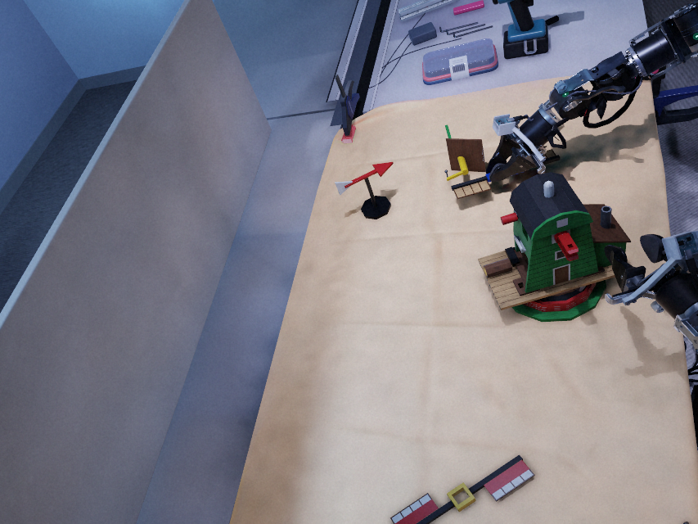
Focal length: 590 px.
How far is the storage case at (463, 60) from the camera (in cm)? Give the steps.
True size ≈ 18.9 cm
Edges: (422, 70), (496, 53)
Size in pixels = √((496 − 422)² + (70 − 53)²) = 76 px
Depth = focal length × true size ÷ size in pixels = 590 × 18.9 ÷ 76 = 146.7 cm
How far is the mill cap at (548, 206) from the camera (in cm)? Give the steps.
True size ≈ 10.1 cm
Edges: (532, 176), (562, 231)
Size in pixels = √((562 − 532)² + (231 − 176)²) = 63 px
Depth = focal length × true size ÷ size in pixels = 590 × 10.1 ÷ 63 = 94.6 cm
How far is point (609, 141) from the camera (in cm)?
123.0
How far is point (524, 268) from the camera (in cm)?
104.0
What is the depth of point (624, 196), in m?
1.132
